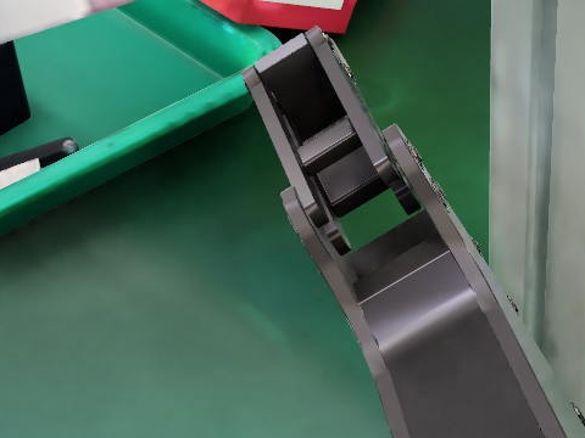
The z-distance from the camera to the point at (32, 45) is 77.8 cm.
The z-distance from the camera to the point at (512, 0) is 41.1 cm.
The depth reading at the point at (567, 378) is 47.8 cm.
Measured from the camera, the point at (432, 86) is 72.0 cm away.
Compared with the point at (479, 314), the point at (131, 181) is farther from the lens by 43.8 cm.
